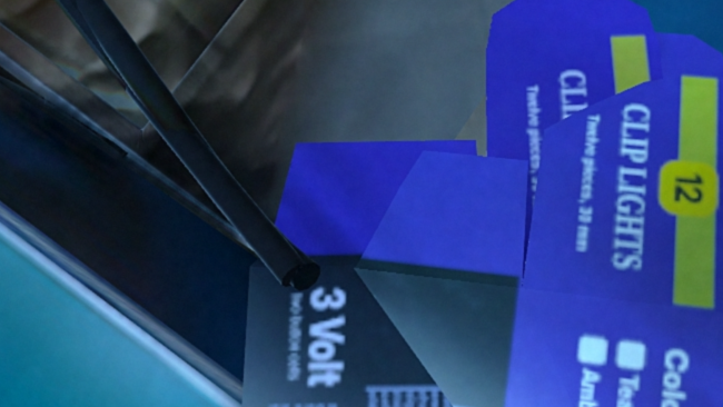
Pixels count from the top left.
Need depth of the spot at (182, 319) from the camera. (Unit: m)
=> 0.924 metres
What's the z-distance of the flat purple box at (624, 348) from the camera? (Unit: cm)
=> 10.2 centimetres
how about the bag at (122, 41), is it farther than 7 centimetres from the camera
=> Yep
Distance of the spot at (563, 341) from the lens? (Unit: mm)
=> 105 millimetres
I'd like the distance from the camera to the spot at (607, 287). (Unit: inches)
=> 4.2 inches
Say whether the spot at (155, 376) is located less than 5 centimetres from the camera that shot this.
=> Nope
